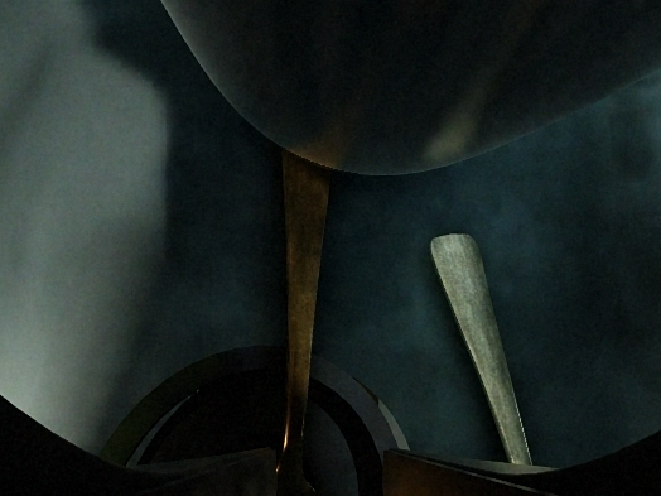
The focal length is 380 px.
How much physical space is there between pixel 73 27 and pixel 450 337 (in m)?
0.16

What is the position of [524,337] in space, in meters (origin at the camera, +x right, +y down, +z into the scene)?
(0.073, 0.033, 0.146)

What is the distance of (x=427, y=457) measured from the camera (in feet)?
0.20

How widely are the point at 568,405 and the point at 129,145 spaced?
177 mm

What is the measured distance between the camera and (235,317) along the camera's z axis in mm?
116

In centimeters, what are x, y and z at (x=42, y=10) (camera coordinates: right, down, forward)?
(-9.1, -7.5, 11.6)

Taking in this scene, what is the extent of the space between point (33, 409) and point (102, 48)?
4.26 inches

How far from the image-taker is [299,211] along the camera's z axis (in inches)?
4.76

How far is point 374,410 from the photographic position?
12.2cm

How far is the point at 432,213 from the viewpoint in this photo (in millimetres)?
147

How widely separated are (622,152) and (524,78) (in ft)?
0.55

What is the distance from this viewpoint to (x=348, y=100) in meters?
0.07

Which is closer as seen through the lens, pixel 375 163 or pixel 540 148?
pixel 375 163

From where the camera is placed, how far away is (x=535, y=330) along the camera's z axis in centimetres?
14.8

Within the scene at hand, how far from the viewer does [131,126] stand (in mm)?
118

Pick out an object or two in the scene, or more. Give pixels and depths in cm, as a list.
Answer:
- spoon [303, 188]: 12.4 cm
- fork [492, 372]: 12.8 cm

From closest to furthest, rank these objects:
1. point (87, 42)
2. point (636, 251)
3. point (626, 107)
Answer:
1. point (87, 42)
2. point (636, 251)
3. point (626, 107)

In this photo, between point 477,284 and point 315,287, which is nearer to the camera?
point 315,287
